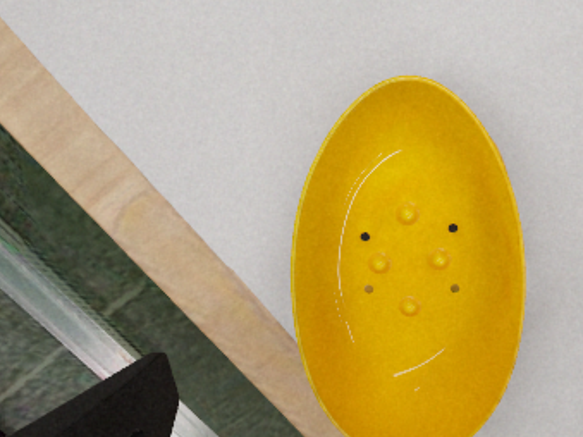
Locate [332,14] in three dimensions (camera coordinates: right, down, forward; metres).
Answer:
(0.018, -0.070, 0.194)

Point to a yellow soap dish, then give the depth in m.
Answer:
[425, 322], 0.198 m

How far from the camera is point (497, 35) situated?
0.18 metres

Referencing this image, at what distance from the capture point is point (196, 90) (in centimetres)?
21.3

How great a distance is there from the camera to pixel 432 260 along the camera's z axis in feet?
0.62

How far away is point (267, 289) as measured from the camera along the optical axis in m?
0.23

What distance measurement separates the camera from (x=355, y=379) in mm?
199

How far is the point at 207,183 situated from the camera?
223 mm

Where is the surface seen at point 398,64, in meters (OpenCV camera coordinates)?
(0.042, -0.055, 0.194)

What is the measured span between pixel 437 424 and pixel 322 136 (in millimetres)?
116

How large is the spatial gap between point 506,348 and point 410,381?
0.161ft

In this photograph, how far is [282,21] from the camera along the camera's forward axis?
0.651 feet

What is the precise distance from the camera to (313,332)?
0.19 meters
